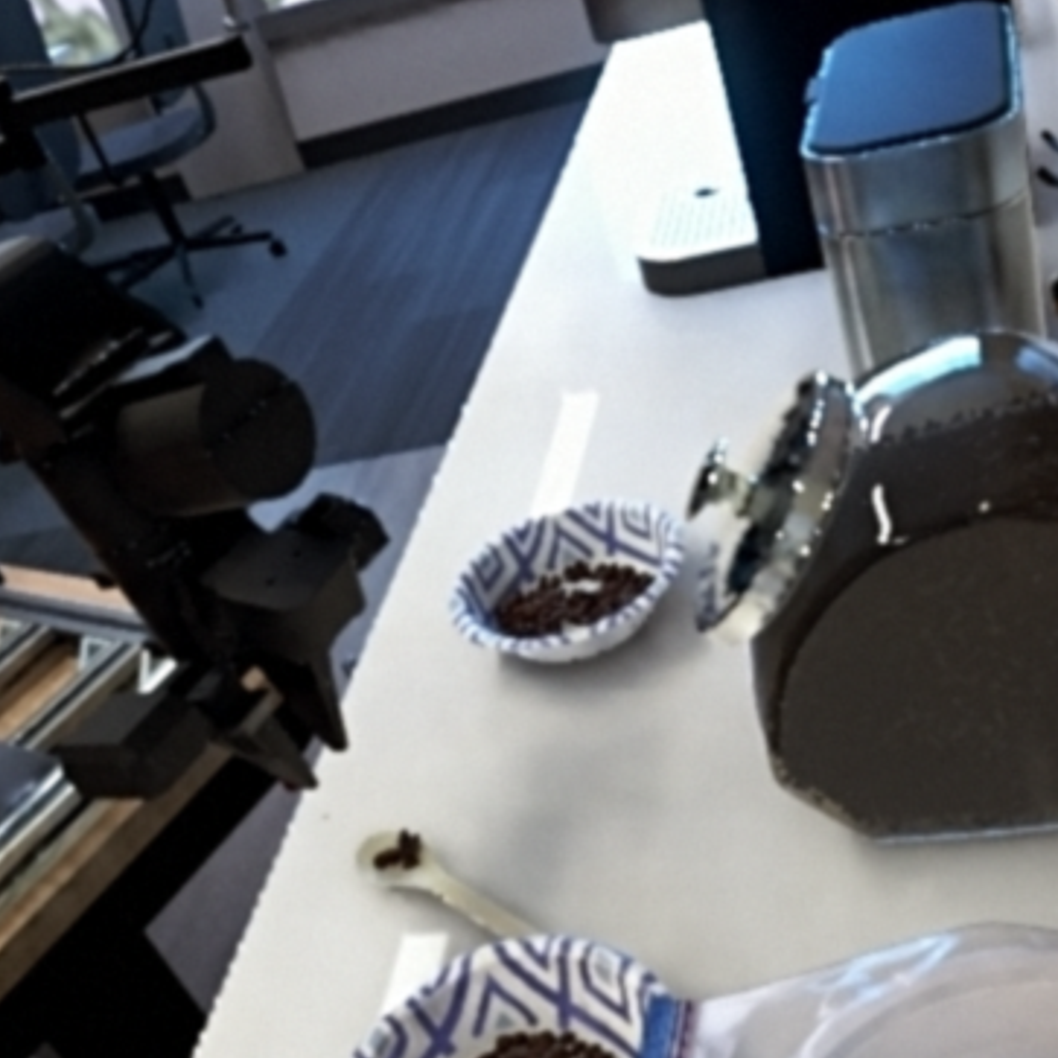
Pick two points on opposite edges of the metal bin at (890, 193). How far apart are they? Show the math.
Real size ≈ 12.0 cm
Opposite edges: (816, 210), (1028, 165)
Apparent size = √((1028 - 816)² + (210 - 165)²) = 217 px
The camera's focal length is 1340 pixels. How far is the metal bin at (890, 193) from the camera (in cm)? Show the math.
Distance from the camera = focal length × real size / apparent size = 1340 × 12.0 / 217 = 74.1 cm
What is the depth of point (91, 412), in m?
0.530
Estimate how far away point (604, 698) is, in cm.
77.3
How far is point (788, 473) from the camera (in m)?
0.561
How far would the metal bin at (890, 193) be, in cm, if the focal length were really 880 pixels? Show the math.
Distance from the camera = focal length × real size / apparent size = 880 × 12.0 / 217 = 48.7 cm
